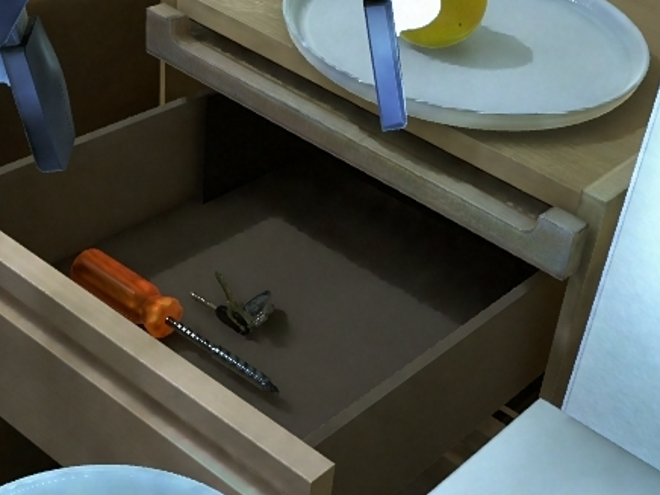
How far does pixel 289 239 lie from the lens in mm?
955

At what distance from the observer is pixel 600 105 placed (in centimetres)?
77.4

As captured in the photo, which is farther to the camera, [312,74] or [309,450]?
[312,74]

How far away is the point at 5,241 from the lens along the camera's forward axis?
28.49 inches

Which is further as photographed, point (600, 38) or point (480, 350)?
point (600, 38)

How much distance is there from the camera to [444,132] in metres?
0.774

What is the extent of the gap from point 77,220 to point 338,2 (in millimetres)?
253

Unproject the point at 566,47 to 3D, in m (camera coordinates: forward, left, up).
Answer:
(0.869, -0.174, 0.147)

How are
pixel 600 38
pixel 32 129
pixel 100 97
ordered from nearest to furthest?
pixel 32 129 → pixel 600 38 → pixel 100 97

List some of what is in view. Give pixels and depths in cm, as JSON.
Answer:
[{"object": "orange screwdriver", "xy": [120, 279], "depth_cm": 84.1}, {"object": "keys", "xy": [258, 306], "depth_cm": 85.0}]

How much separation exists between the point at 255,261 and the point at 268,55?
163mm

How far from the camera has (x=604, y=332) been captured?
0.461 meters

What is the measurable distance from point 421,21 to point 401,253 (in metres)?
0.656

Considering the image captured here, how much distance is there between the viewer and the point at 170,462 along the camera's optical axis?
2.200 feet

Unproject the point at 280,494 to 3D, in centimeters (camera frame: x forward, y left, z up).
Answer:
(62.8, 2.6, -13.1)

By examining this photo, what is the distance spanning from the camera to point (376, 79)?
1.008 ft

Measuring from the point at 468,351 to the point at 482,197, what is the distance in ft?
0.337

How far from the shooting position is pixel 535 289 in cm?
77.5
